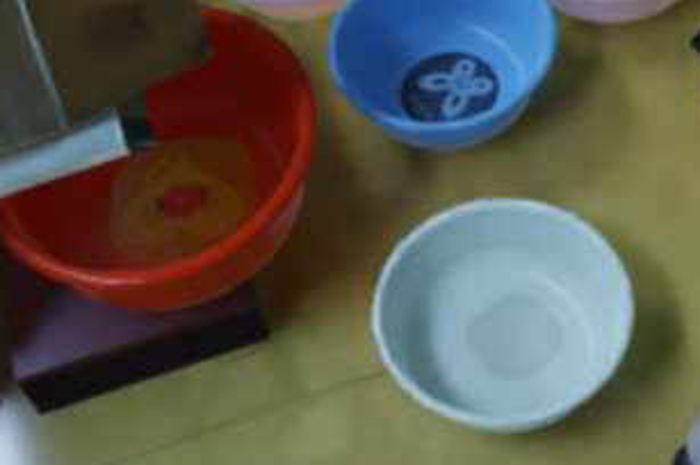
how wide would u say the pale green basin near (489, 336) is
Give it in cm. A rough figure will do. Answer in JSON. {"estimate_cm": 34}
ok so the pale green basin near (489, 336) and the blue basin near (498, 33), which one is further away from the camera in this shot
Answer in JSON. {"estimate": "blue basin"}
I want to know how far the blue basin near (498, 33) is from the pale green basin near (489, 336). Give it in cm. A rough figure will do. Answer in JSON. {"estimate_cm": 55}
